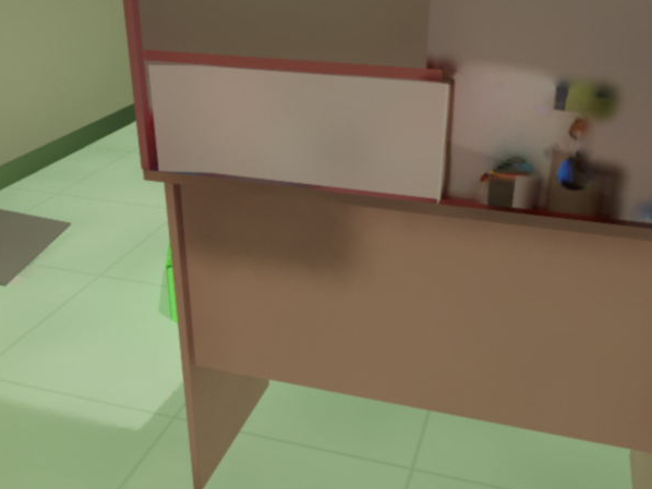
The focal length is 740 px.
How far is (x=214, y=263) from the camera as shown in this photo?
136.8 cm

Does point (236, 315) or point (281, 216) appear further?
point (236, 315)

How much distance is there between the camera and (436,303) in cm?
126.2

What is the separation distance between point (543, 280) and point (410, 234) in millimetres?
225

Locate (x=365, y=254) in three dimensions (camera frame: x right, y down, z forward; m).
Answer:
(0.068, 0.017, 1.264)

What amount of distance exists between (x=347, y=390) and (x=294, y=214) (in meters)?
0.364

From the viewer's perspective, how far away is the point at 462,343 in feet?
4.199

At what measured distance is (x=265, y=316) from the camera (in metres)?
1.384

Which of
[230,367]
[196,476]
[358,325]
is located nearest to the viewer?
[358,325]

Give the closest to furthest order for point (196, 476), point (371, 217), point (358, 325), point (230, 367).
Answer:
point (371, 217) < point (358, 325) < point (230, 367) < point (196, 476)

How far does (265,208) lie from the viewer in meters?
1.286

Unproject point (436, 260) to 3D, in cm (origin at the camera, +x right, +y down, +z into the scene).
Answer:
(18.4, 2.7, 122.9)

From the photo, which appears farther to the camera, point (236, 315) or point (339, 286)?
point (236, 315)

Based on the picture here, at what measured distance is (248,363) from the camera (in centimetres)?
144.4

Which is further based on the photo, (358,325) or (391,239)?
(358,325)

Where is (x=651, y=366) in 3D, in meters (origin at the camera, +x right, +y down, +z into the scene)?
(0.525, 0.197, 1.192)

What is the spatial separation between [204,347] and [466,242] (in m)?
0.576

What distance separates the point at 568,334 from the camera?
3.979 feet

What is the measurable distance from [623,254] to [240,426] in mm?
1028

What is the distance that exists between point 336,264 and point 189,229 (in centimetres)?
28.4

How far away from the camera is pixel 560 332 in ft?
3.988

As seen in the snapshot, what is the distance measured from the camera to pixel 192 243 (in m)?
1.364

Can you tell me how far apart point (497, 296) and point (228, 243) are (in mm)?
485
